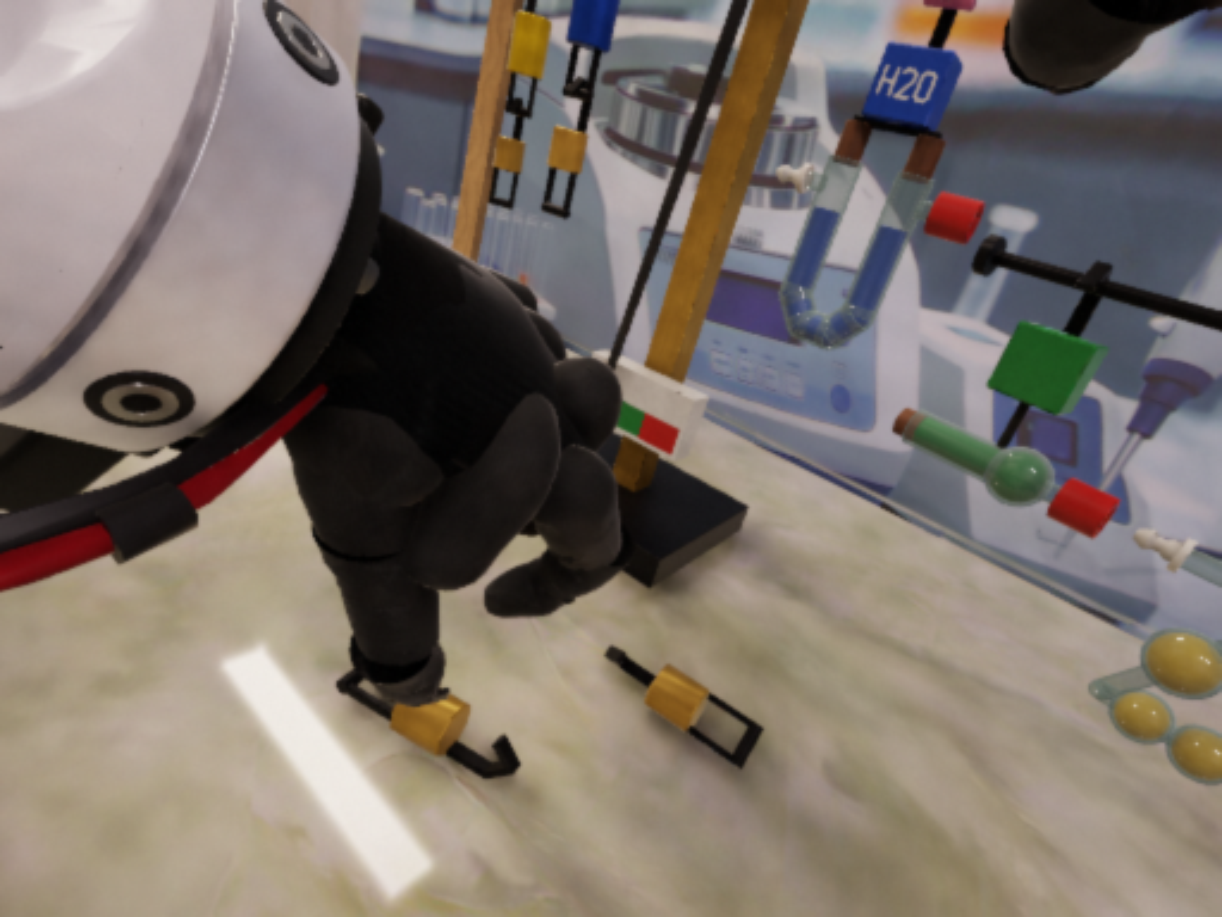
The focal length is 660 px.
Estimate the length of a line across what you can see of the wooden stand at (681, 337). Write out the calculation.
Actual size ≈ 28.0 cm
Endpoints: (652, 587), (716, 43)
Size in pixels = √((716 - 652)² + (587 - 43)²) = 548 px
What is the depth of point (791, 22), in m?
0.33
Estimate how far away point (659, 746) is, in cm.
27.5
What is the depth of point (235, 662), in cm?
25.7
